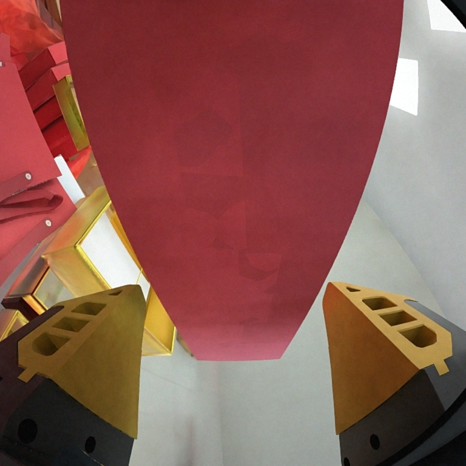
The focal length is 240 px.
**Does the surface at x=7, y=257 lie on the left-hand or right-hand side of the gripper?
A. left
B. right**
A

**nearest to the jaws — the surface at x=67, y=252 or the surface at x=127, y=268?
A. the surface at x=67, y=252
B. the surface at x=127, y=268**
A

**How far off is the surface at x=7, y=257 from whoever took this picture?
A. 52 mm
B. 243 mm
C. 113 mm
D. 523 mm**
C

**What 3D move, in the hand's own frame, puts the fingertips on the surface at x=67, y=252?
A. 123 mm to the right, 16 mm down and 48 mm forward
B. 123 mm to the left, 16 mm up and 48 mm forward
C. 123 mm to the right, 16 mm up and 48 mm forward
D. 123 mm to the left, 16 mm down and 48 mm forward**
D

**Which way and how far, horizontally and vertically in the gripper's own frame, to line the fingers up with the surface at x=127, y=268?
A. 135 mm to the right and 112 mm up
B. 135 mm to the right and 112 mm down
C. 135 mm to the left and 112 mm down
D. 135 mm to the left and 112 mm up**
C

